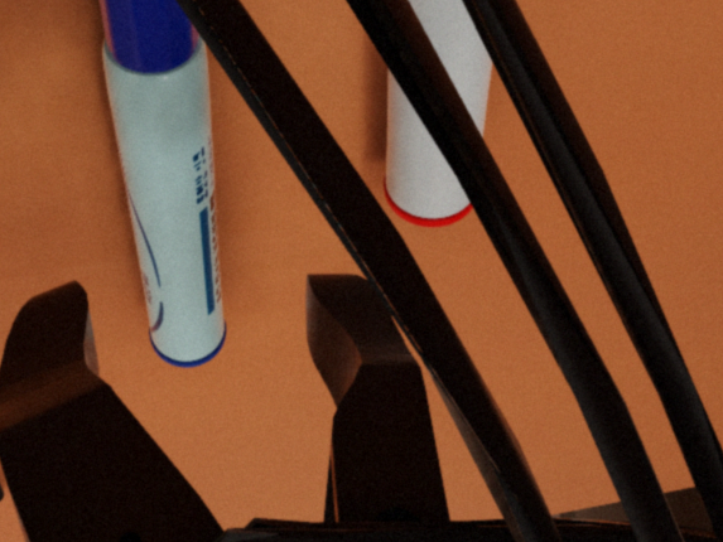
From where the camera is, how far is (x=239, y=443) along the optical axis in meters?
0.311

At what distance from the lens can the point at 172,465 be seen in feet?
0.291

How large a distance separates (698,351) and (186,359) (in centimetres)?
20.6

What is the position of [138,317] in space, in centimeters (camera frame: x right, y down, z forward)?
(-5.7, 1.2, 22.2)

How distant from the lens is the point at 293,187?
191 millimetres

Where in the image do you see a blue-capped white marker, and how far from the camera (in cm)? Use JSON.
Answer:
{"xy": [160, 109], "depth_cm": 13.5}

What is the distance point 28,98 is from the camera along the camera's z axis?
0.487 ft

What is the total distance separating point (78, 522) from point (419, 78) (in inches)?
2.86

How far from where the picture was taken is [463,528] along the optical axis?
6.7 centimetres

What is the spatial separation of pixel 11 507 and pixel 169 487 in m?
0.258

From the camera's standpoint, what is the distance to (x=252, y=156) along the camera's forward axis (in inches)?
7.02

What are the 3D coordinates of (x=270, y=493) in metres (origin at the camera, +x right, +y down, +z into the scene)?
(-0.038, 0.089, 0.365)

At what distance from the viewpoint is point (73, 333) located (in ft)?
0.366

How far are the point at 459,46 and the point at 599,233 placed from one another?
119 millimetres

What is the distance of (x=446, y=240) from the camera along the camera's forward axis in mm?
226
